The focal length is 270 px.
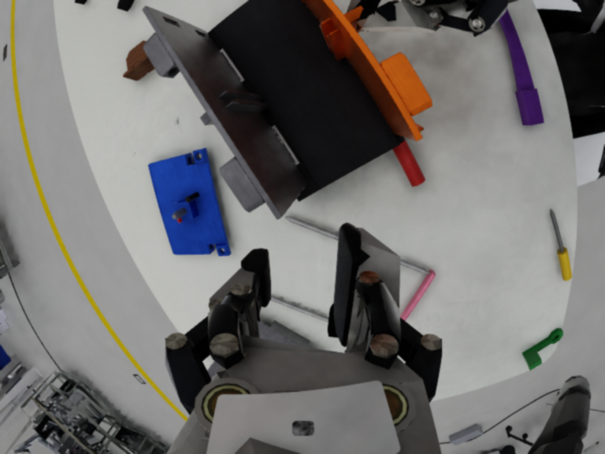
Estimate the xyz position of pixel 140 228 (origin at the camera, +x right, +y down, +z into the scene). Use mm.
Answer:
(-222, 2, 329)

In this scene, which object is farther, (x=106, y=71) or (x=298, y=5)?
(x=106, y=71)

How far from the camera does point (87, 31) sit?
0.231 metres

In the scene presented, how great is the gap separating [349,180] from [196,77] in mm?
165

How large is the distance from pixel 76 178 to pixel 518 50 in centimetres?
180.0

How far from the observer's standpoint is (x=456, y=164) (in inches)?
8.91

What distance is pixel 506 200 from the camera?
0.742 feet

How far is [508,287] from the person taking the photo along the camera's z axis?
0.850ft

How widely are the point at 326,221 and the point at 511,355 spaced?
13.96 inches

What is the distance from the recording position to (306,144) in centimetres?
21.9

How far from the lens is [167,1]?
0.683 ft

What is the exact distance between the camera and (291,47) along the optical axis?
0.190 metres

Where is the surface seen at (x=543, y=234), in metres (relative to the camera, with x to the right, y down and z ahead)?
(0.277, 0.009, 0.227)

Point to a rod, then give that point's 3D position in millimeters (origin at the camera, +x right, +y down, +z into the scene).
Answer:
[420, 292], at (128, 71, 273)

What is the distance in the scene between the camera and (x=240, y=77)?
206 millimetres

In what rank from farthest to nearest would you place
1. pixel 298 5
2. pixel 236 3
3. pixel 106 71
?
pixel 106 71
pixel 236 3
pixel 298 5

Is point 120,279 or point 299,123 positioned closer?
point 299,123

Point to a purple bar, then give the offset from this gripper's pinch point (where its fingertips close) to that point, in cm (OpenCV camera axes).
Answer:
(533, 104), offset (21.6, -13.4, 1.8)

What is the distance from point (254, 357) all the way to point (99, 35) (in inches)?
16.84
